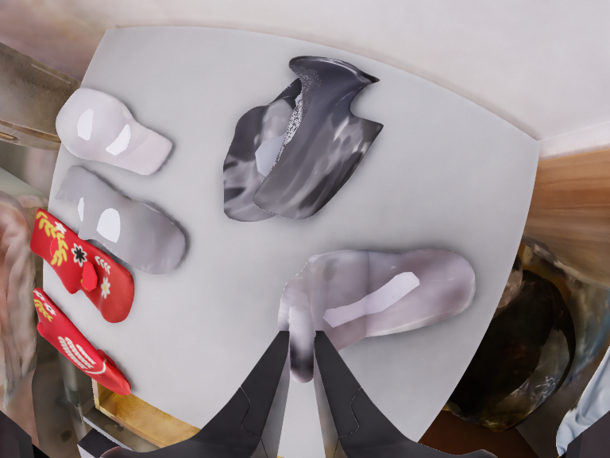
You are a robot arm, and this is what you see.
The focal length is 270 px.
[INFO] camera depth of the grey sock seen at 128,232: 18.1 centimeters
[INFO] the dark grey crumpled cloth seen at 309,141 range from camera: 16.6 centimeters
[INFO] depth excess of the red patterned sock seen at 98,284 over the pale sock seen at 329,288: 4.5 centimeters
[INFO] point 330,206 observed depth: 17.7 centimeters
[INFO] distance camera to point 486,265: 17.3 centimeters
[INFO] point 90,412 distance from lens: 26.5 centimeters
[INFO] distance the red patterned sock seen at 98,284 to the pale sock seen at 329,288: 20.4 centimeters
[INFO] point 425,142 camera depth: 16.9 centimeters
